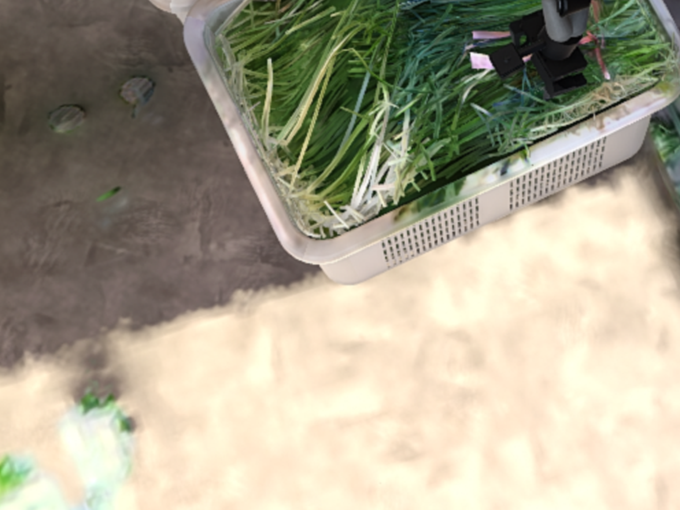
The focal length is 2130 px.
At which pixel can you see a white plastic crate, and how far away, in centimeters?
[351, 251], 321.8 centimeters

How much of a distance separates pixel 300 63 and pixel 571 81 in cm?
42.6

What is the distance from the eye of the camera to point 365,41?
3.254 m

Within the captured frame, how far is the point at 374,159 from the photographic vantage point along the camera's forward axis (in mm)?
3239

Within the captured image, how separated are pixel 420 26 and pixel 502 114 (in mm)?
193

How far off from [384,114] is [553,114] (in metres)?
0.263

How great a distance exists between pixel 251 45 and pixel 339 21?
0.476 feet

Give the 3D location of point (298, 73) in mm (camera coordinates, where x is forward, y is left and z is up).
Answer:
(3307, 65, 282)

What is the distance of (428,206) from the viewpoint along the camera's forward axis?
10.539 ft

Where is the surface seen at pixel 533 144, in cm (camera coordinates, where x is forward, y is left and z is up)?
(327.4, -29.9, 17.0)

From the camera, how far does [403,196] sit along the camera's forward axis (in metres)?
3.243

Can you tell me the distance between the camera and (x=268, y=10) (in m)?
3.358

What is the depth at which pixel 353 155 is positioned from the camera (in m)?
3.287

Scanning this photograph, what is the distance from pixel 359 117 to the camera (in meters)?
3.296

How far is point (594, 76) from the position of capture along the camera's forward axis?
3245 mm
